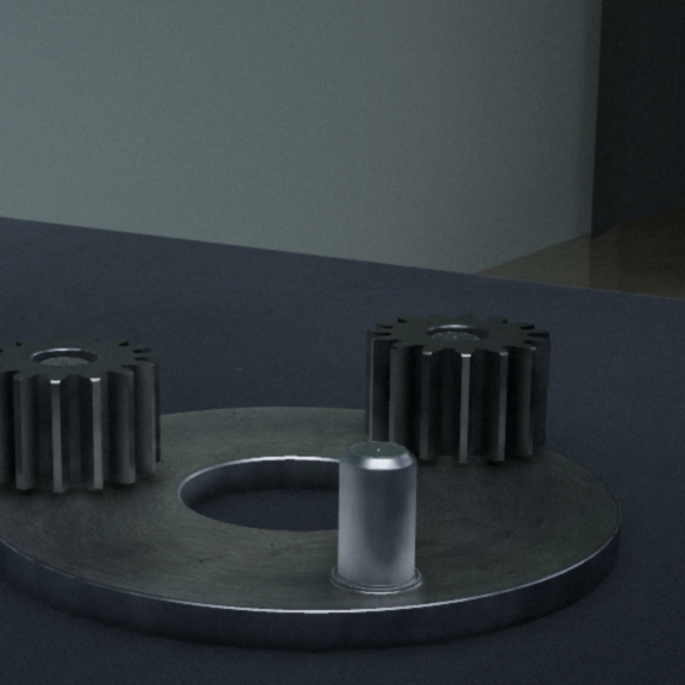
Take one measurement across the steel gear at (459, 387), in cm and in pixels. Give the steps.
Actual span: about 4.2 cm
Endpoints: (366, 384), (548, 391)
Apparent span = sqrt((548 - 366)^2 + (391 - 384)^2) = 182 px
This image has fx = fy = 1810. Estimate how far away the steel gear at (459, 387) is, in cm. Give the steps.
Distance from the camera = focal length * actual span / apparent span = 1810 * 4.2 / 182 = 41.8 cm
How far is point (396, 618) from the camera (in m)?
0.33
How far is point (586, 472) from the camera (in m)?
0.40
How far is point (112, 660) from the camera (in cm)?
32.8
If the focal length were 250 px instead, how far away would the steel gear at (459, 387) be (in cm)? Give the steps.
Distance from the camera = focal length * actual span / apparent span = 250 * 4.2 / 182 = 5.8 cm
